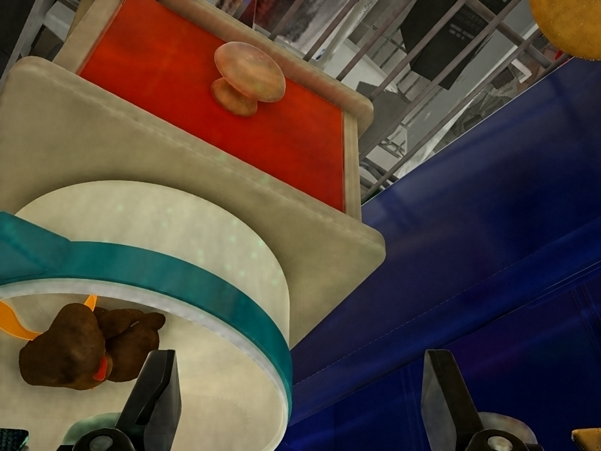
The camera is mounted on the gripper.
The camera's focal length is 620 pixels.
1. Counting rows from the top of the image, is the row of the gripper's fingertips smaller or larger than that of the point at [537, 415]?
The row number is smaller for the gripper's fingertips.
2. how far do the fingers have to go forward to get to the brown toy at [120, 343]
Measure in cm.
The brown toy at [120, 343]: 7.0 cm.
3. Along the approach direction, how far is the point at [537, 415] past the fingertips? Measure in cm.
The point at [537, 415]: 12.2 cm.
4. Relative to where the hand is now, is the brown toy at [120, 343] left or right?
My answer: left.
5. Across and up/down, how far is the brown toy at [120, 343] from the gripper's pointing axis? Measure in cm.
Move the gripper 7.4 cm to the left and 3.2 cm down.
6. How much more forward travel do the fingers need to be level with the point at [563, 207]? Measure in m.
Approx. 0.069 m.
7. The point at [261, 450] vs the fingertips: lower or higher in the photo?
In the photo, the point at [261, 450] appears lower than the fingertips.
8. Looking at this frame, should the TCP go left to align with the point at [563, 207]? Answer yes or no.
No
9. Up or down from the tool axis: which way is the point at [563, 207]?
For pointing at the point at [563, 207], the required vertical shift in the gripper's own frame is up.
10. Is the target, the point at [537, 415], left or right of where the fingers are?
Right.
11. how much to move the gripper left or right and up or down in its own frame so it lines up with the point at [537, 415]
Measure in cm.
Aligning the claw with the point at [537, 415] in the gripper frame takes 12.6 cm to the right and 10.4 cm down.
